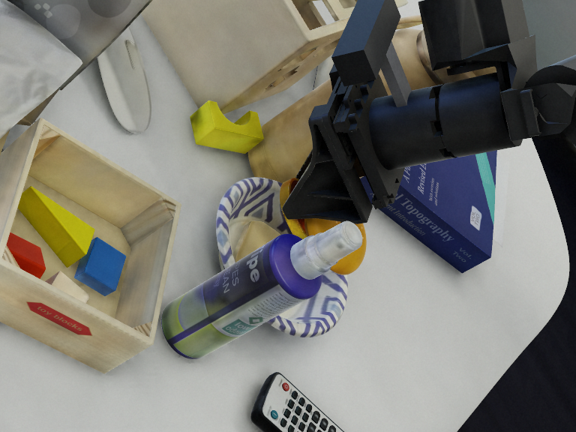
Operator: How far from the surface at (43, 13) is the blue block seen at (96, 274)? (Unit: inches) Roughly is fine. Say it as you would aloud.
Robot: eight inches
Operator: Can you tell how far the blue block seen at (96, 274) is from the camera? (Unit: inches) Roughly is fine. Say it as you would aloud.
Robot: thirty-four inches
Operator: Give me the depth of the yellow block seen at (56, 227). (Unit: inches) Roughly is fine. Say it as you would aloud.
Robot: thirty-three inches
